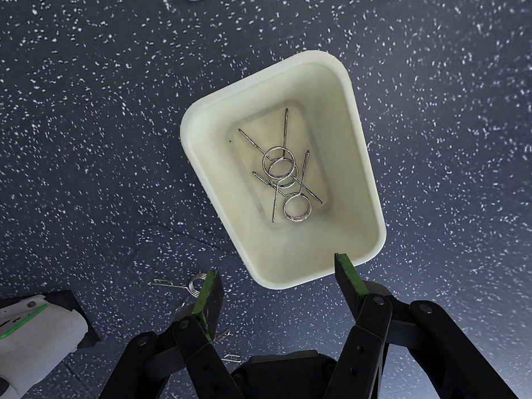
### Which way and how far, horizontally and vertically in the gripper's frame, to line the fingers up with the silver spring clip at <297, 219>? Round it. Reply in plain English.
To line the gripper up with the silver spring clip at <297, 219> in its own frame, it should move 2 inches right and 3 inches down.

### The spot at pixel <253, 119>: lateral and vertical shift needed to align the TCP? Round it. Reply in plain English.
In the plane perpendicular to the gripper's axis, the tool must move to align with the spot at pixel <253, 119> by 1 inch left and 5 inches up.

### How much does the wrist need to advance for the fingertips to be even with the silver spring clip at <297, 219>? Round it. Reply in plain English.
Measured along the approach axis, the fingertips are short of the silver spring clip at <297, 219> by 9 inches.

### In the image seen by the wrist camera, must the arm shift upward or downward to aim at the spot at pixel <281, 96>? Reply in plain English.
In my own camera frame, to point at the spot at pixel <281, 96> I have to go up.

